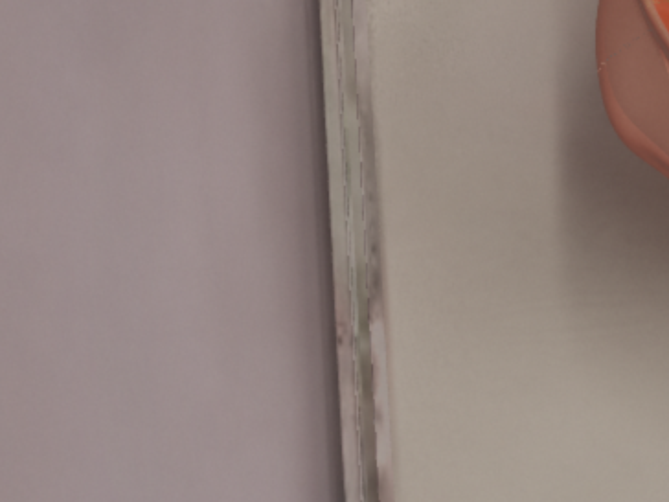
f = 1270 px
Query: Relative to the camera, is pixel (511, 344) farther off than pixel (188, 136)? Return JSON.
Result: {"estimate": true}
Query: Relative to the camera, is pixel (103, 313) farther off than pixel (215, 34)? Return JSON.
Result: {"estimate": false}
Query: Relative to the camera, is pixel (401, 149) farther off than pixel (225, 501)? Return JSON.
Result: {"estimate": true}
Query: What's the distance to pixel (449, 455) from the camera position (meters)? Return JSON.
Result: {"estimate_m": 0.653}
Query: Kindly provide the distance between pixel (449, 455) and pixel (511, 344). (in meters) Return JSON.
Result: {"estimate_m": 0.066}
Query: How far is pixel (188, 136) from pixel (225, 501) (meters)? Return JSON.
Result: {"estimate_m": 0.157}
